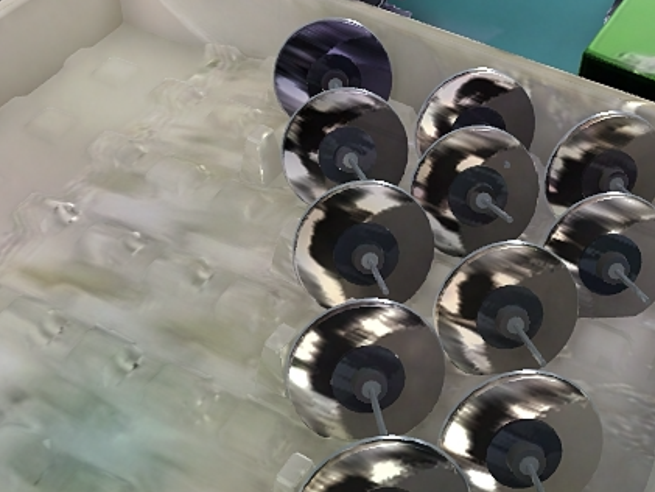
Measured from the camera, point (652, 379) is 223 mm away.
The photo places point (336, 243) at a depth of 230 mm.
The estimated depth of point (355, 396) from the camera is 206 mm.
